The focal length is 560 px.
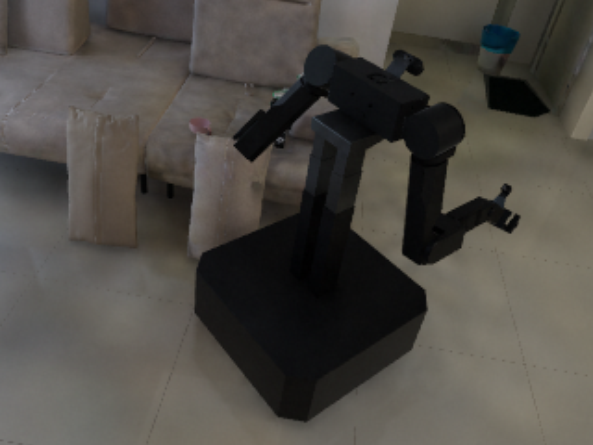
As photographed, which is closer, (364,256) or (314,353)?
(314,353)

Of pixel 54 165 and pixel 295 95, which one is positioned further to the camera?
pixel 54 165

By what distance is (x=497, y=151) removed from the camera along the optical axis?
3211mm

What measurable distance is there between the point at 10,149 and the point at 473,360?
77.41 inches

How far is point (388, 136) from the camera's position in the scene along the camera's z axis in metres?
1.476

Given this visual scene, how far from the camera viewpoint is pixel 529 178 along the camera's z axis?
3.022 m

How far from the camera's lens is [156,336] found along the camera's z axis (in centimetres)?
193.7

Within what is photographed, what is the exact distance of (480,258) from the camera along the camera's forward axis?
2469 mm

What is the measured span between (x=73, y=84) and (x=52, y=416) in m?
1.463

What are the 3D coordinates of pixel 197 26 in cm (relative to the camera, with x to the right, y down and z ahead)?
(-45.9, -90.4, 255.5)

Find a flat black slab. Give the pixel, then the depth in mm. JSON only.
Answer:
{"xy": [493, 106], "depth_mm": 3635}

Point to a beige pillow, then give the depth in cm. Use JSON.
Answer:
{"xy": [110, 162], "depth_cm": 209.9}

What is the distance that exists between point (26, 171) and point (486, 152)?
93.97 inches

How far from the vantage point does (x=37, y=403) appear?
169.9 centimetres

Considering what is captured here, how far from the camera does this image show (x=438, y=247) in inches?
63.21

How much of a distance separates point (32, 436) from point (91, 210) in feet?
2.754

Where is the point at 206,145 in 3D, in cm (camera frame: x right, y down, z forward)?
(-33.4, -28.7, 207.6)

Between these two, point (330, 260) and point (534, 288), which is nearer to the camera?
point (330, 260)

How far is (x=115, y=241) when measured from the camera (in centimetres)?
220.4
